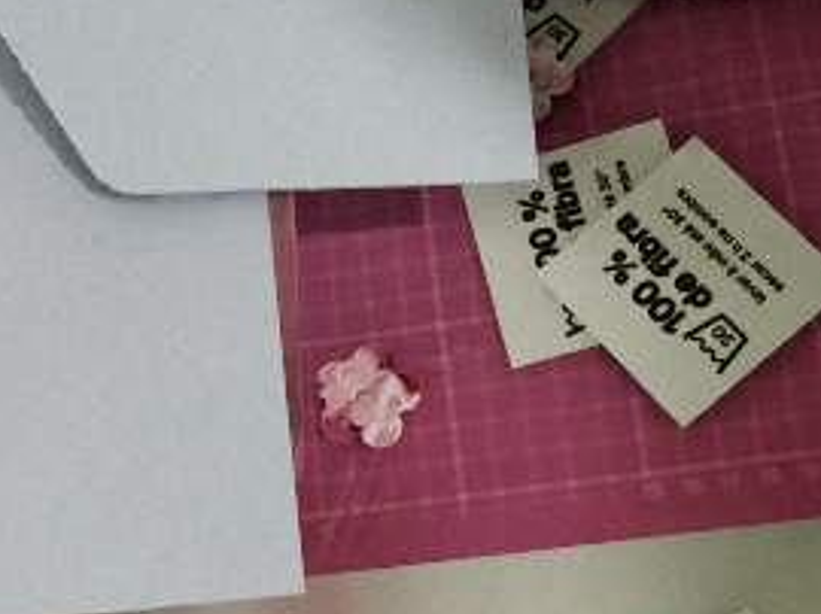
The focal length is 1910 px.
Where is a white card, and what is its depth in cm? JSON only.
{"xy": [688, 305], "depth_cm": 52.9}
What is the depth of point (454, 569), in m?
0.53
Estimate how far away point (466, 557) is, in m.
0.53
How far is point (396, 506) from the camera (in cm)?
54.1
